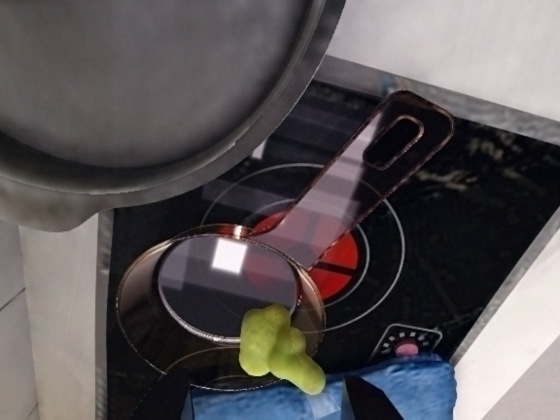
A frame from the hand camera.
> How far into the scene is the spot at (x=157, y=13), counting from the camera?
38 millimetres.
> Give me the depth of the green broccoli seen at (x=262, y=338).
131 millimetres.
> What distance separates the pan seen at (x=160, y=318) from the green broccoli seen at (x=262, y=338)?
54 millimetres.
